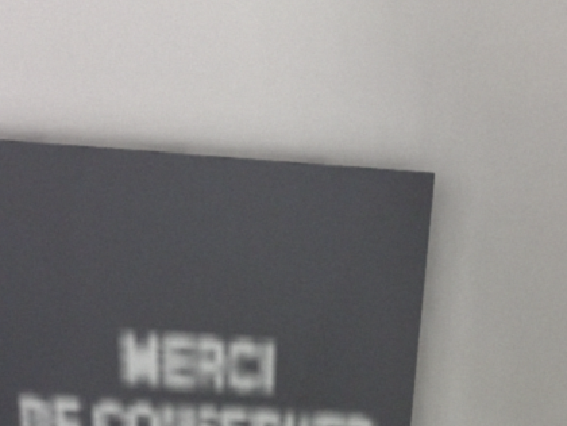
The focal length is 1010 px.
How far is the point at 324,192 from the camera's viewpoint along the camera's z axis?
0.08 meters

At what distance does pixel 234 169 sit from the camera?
0.264 feet

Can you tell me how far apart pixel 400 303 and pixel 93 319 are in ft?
0.09

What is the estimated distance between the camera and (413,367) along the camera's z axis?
0.09 metres

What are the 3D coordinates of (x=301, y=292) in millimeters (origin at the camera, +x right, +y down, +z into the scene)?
(2, 7, 85)

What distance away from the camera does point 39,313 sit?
0.09 metres

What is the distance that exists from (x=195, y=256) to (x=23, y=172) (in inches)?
0.60

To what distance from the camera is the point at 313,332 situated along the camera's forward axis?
0.284 ft

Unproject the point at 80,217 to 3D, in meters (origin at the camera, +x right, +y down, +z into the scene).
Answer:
(-0.016, 0.000, 0.082)

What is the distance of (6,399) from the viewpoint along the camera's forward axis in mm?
88

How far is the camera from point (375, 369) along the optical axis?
3.48 inches

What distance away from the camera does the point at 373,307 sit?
86 millimetres

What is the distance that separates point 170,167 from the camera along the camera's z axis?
80mm

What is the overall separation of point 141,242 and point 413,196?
2.3 centimetres

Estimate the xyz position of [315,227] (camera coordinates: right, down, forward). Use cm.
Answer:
(0.3, 0.1, 8.3)
